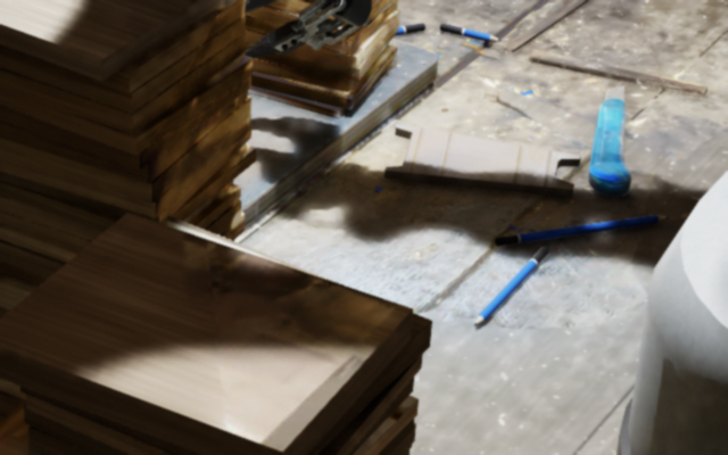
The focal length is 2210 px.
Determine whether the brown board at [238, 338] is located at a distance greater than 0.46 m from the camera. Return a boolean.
true
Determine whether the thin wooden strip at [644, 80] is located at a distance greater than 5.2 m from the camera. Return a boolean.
false
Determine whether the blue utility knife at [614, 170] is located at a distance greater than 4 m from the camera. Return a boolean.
false
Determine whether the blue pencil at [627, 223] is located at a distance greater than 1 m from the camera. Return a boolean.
true
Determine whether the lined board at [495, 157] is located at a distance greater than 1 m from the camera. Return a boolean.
true
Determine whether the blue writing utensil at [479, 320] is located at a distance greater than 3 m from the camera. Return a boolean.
false
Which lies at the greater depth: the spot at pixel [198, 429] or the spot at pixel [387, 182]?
the spot at pixel [387, 182]
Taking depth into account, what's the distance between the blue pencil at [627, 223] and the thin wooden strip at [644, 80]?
0.27 m
